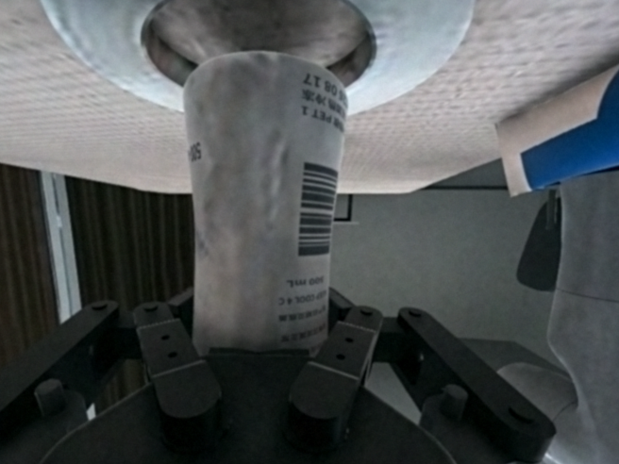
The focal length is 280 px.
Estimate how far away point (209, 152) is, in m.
0.087
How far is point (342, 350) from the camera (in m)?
0.077
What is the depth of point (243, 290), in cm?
9.1
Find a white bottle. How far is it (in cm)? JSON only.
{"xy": [262, 207], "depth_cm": 8.6}
